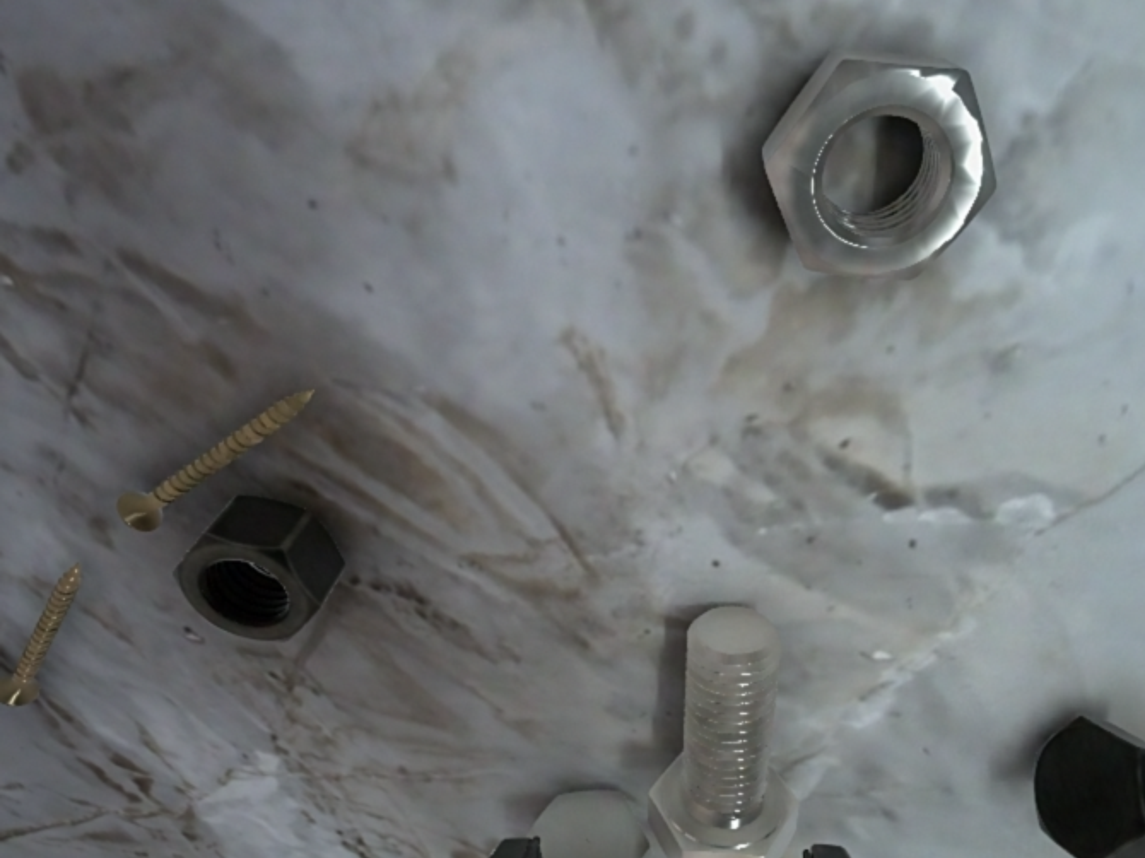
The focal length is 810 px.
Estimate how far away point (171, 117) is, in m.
0.100
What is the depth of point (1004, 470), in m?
0.119
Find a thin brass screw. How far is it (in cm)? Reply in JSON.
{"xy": [135, 510], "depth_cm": 12.8}
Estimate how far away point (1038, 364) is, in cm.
11.0
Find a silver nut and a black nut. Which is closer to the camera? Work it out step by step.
Silver nut: pixel (882, 81), depth ≈ 8.1 cm
Black nut: pixel (216, 592), depth ≈ 13.0 cm
Depths: 8.1 < 13.0
Answer: silver nut
